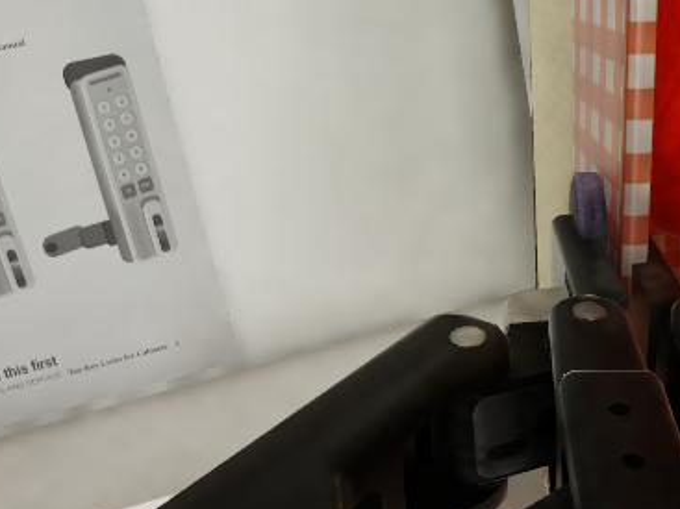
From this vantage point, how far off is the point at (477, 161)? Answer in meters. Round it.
Roughly 0.43 meters.
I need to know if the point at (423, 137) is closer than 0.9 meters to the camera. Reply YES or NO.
YES
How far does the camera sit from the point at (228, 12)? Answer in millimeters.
Somewhere near 391 millimeters.
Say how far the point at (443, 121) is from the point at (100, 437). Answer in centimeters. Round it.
Estimated: 22 centimeters.
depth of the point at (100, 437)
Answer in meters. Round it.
0.42 meters from the camera.
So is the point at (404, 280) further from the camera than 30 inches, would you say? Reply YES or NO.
NO
